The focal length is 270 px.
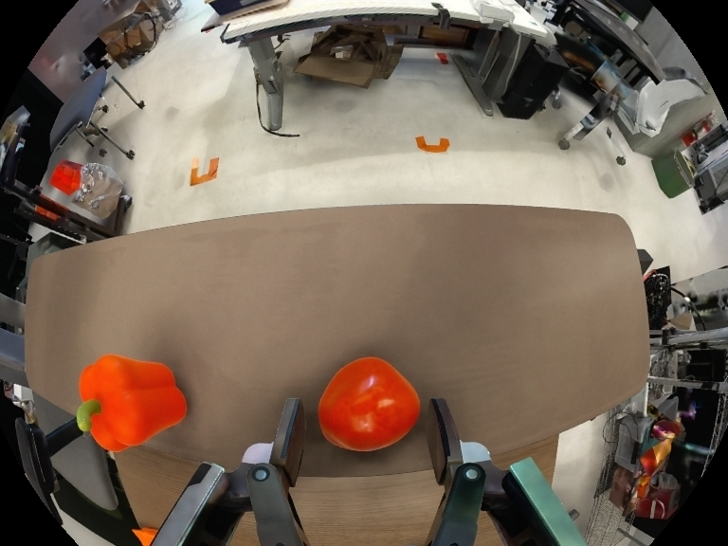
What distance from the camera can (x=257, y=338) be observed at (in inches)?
5.29

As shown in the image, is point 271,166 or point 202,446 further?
point 271,166

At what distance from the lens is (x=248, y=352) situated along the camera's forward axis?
0.435 ft

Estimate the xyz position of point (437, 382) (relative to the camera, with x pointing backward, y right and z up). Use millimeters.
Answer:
(-130, 38, -57)

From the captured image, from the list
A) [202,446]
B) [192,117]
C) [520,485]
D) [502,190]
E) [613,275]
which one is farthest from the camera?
[192,117]

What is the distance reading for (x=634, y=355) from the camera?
0.130m

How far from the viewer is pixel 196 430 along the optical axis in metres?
0.121

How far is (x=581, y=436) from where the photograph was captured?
2.794 ft

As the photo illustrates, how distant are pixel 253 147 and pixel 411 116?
0.764 meters

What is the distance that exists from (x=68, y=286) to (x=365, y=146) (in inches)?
45.29

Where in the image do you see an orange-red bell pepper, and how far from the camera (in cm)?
(136, 392), 8.3 cm

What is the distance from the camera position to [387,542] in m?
0.211

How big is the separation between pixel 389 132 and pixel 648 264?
1167mm

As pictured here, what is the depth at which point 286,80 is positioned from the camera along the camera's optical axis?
1.198m

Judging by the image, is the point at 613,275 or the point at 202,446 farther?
the point at 613,275

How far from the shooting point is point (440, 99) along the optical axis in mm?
1176

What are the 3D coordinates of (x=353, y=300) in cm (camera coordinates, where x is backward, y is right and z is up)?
(-13.9, -0.6, -1.4)

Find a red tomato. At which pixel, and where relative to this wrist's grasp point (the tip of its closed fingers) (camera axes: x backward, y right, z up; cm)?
(349, 418), offset (3.4, -0.7, 1.3)

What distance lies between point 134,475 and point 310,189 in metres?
1.066
